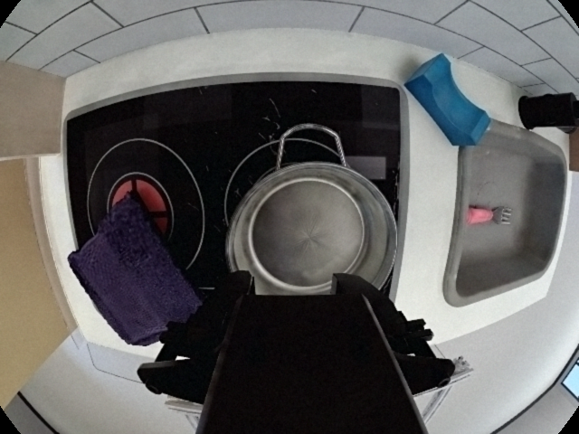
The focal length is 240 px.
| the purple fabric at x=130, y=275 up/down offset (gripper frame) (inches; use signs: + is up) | -0.6 |
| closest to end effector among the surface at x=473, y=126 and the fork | surface at x=473, y=126 |
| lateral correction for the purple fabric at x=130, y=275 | left |
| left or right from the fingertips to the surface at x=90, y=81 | left |
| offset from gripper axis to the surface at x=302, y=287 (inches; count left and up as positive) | -0.3, -1.1 |
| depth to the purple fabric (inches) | 5.7 |
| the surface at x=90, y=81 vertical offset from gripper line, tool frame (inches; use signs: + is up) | 5.5 |
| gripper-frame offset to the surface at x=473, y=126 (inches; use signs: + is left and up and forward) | -4.9, 3.7, 1.2 |
